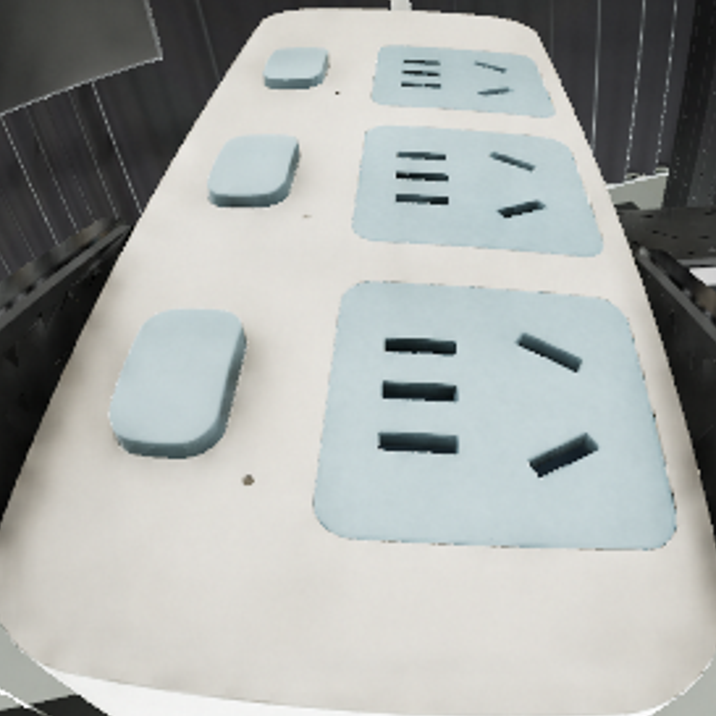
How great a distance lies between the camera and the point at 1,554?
5.3cm

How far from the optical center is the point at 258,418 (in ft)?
0.207

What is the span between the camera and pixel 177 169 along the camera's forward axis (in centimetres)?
9.8

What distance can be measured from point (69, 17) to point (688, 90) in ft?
4.201

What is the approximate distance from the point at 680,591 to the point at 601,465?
14 mm

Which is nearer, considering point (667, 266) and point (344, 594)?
point (344, 594)

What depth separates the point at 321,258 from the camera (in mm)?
80

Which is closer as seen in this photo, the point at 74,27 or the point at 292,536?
the point at 292,536

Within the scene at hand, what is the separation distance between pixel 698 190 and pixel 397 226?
140.8 cm

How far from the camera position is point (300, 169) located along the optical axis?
95mm

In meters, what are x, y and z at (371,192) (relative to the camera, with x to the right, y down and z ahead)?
(0.002, -0.023, 0.090)

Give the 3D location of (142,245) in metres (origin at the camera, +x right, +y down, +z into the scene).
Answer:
(-0.028, -0.015, 0.084)

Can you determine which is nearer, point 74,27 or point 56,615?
point 56,615

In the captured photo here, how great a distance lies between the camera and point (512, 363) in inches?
2.67

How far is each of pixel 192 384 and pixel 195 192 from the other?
0.040m

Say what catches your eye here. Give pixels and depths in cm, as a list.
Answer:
- white power strip (489, 436): 6.1 cm

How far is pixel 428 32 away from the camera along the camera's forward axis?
0.141 m

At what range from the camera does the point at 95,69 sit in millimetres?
1291
